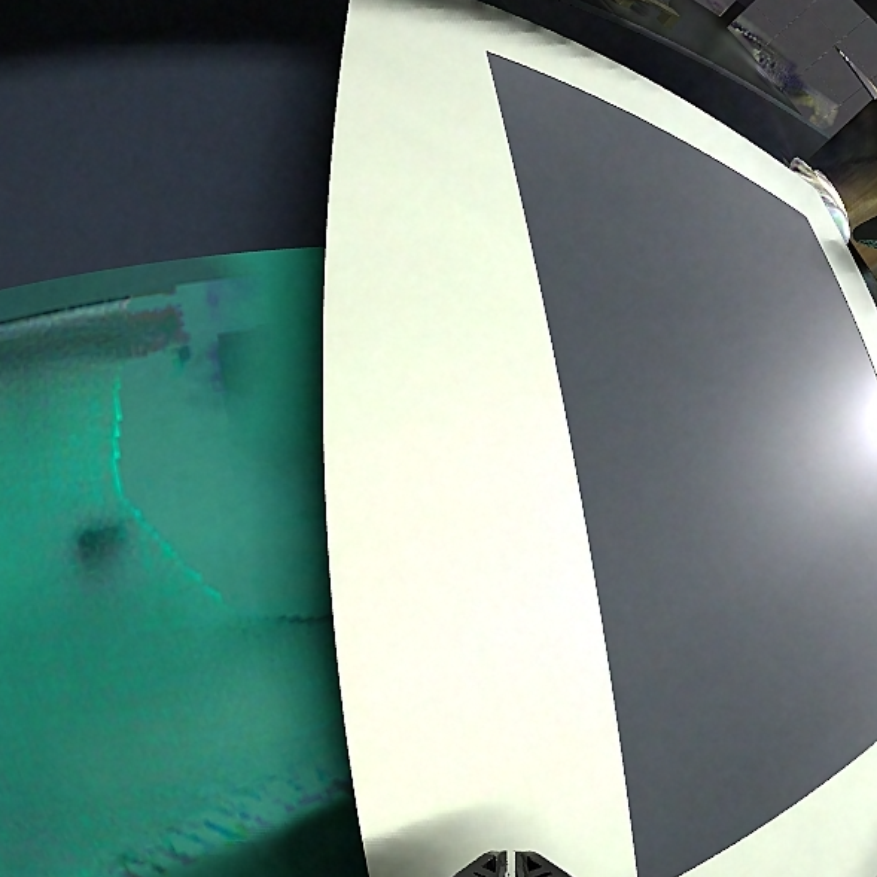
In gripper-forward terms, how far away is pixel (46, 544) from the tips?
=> 0.030m.
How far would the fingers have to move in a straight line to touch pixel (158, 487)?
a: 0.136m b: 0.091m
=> a
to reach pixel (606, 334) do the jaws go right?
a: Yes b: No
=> a
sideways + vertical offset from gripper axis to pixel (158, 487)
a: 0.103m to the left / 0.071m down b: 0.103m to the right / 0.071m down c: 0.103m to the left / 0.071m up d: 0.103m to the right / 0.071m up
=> c
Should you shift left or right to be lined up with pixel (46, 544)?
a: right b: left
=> b
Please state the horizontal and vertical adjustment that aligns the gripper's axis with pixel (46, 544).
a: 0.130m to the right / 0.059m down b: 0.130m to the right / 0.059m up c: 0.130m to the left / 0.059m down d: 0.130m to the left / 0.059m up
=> d
